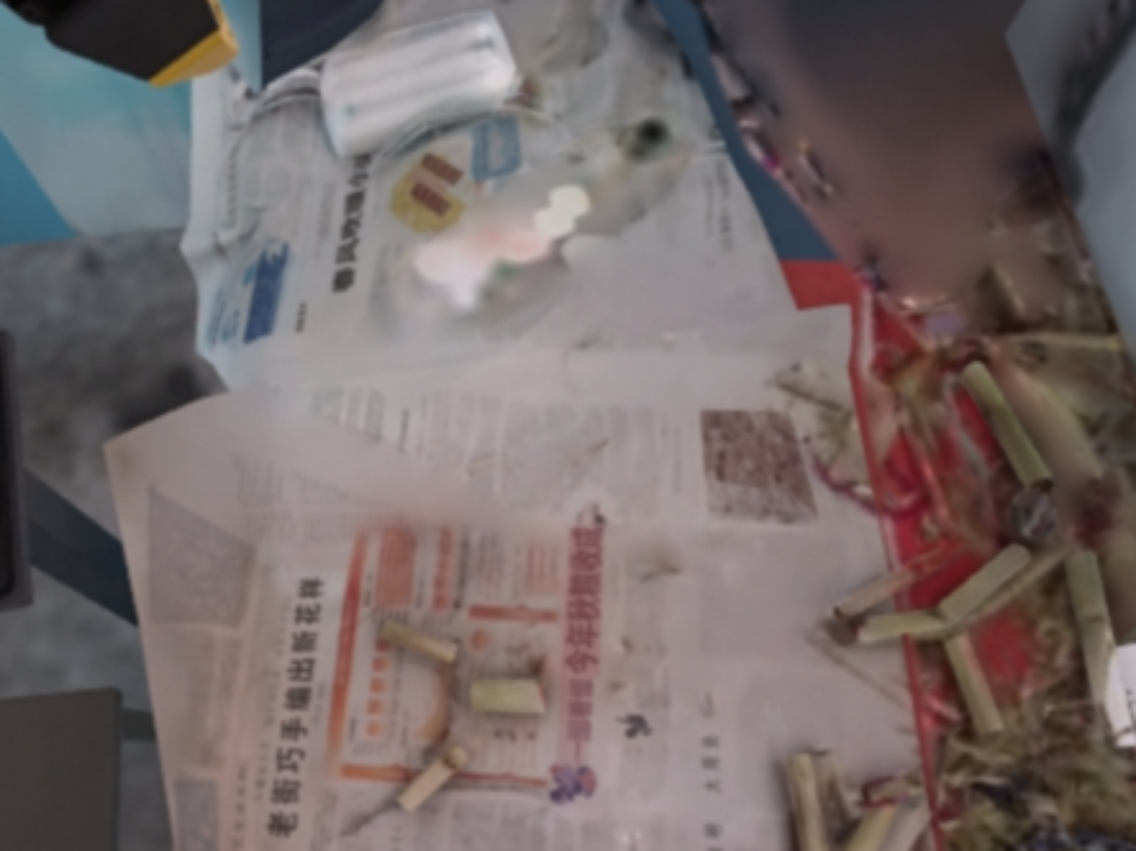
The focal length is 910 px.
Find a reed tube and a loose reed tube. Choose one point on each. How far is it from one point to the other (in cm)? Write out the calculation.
Reed tube: pixel (485, 693), depth ≈ 55.6 cm
Loose reed tube: pixel (444, 767), depth ≈ 54.8 cm
Gap across the image ≈ 5.0 cm
Depth gap = 55.6 - 54.8 = 0.8 cm
Distance = √(gap across the image² + depth gap²) = √(5.0² + 0.8²) = 5.1 cm
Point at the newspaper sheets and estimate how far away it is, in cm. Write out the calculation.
Location: (467, 501)
Edge pixels: (159, 755), (904, 652)
Apparent size = √((904 - 159)² + (755 - 652)²) = 752 px
True size ≈ 48.1 cm
Distance from the camera = focal length · true size / apparent size = 910 · 48.1 / 752 = 58.2 cm
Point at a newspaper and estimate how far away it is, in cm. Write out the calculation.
Location: (460, 255)
Edge pixels: (190, 194), (712, 120)
Apparent size = √((712 - 190)² + (194 - 120)²) = 527 px
True size ≈ 42.1 cm
Distance from the camera = focal length · true size / apparent size = 910 · 42.1 / 527 = 72.7 cm
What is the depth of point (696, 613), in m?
0.589
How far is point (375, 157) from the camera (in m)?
0.717
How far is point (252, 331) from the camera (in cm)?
67.5
